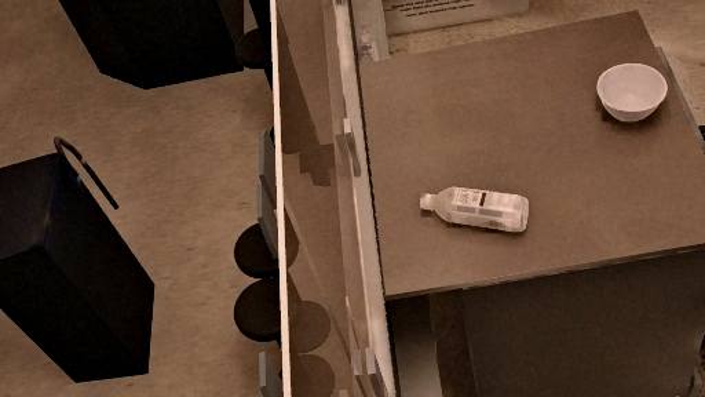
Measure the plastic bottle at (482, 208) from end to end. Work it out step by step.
Actual span ≈ 20.5 cm
Edge pixels: (420, 199), (527, 215)
Span in the image = √((527 - 420)² + (215 - 199)²) = 108 px
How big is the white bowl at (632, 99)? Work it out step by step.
Actual span ≈ 13.1 cm
Edge pixels: (608, 112), (653, 67)
Span in the image = √((653 - 608)² + (112 - 67)²) = 64 px
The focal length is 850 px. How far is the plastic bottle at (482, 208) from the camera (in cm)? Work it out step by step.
Distance = focal length · actual span / span in the image = 850 · 20.5 / 108 = 161.3 cm
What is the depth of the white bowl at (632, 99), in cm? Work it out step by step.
Distance = focal length · actual span / span in the image = 850 · 13.1 / 64 = 174.0 cm
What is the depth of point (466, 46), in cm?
191.4
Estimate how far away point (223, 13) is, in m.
3.08
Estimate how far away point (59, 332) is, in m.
2.32
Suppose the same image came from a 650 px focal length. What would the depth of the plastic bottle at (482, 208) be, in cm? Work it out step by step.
Distance = focal length · actual span / span in the image = 650 · 20.5 / 108 = 123.4 cm
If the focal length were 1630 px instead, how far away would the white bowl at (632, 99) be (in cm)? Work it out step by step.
Distance = focal length · actual span / span in the image = 1630 · 13.1 / 64 = 333.6 cm
